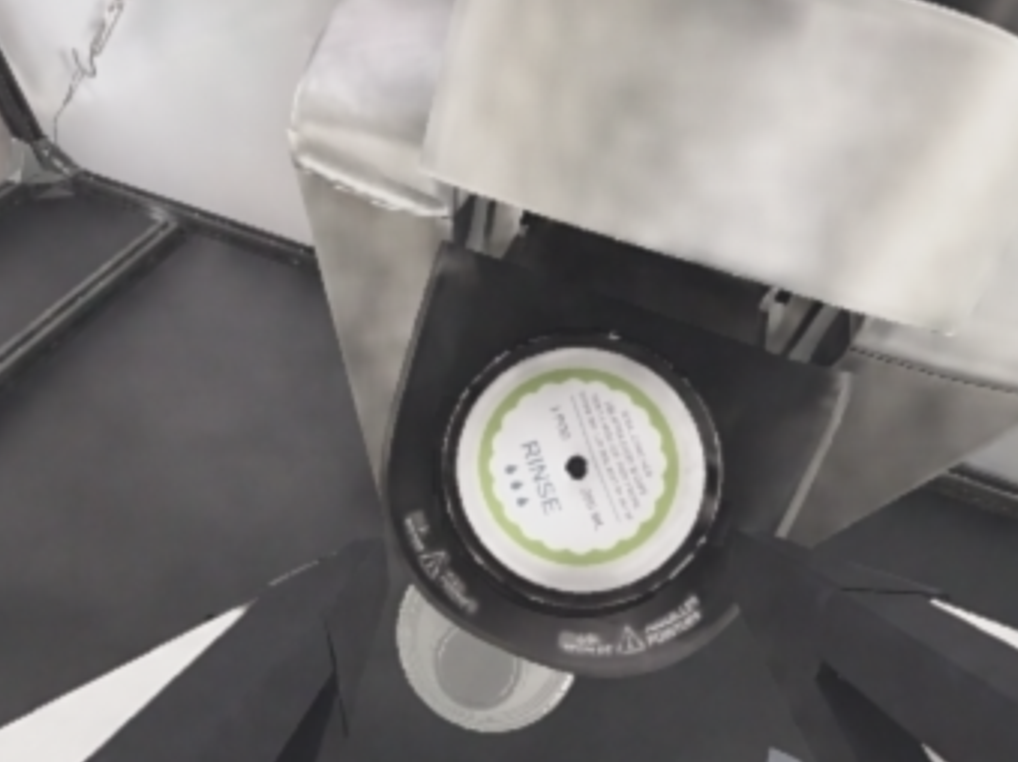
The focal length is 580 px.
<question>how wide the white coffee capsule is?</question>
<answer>about 0.050 metres</answer>
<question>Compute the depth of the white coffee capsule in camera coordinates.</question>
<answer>about 0.120 metres</answer>
